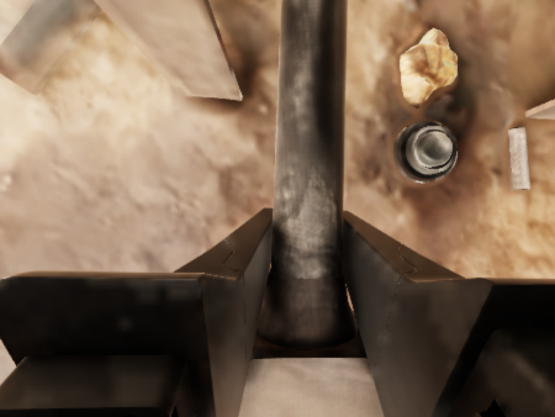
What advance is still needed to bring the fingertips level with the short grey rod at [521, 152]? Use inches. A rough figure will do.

Still 3in.

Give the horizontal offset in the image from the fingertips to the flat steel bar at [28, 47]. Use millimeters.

Approximately 167mm to the left.

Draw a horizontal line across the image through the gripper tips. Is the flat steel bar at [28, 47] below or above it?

In the image, the flat steel bar at [28, 47] is above the gripper tips.

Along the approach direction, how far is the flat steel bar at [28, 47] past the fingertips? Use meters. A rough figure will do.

About 0.10m along the axis.

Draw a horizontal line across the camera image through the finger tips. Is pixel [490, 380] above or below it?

Pixel [490, 380] appears below the finger tips in the camera image.

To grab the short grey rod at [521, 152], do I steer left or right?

The short grey rod at [521, 152]? right.

